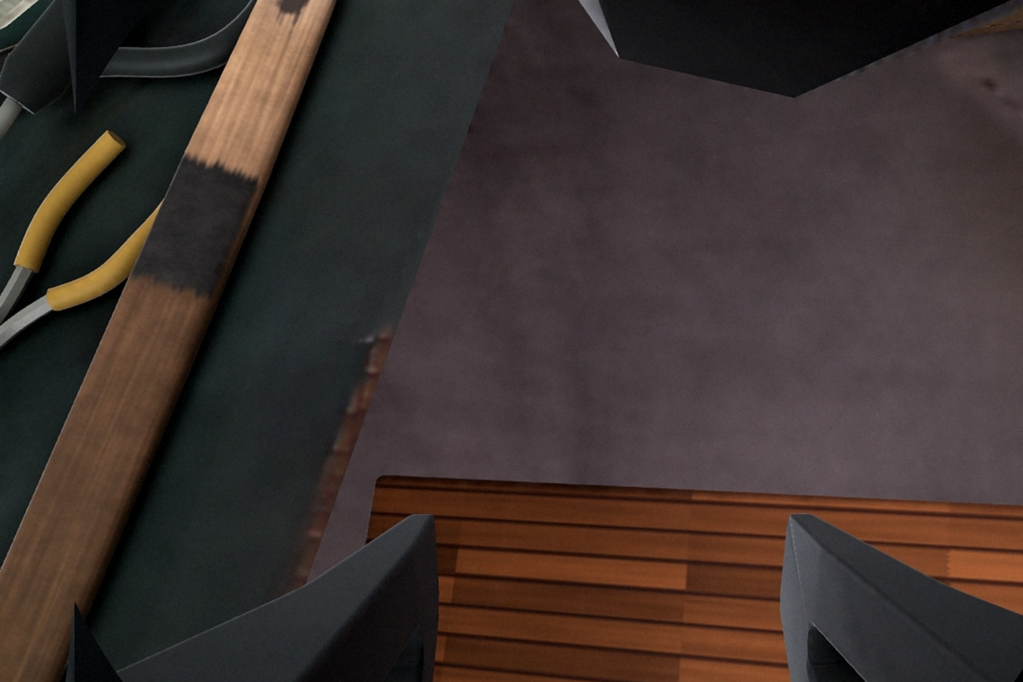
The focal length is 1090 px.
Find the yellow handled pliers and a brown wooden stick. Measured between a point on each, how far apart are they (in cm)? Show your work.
Yellow handled pliers: pixel (51, 208), depth ≈ 36.0 cm
Brown wooden stick: pixel (226, 202), depth ≈ 33.7 cm
Offset in the image plane ≈ 6.5 cm
Depth offset = 36.0 - 33.7 = 2.3 cm
Distance = √(offset in the image plane² + depth offset²) = √(6.5² + 2.3²) = 6.9 cm
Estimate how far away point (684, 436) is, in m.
1.076
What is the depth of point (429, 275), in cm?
121.8
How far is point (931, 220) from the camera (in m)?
1.082
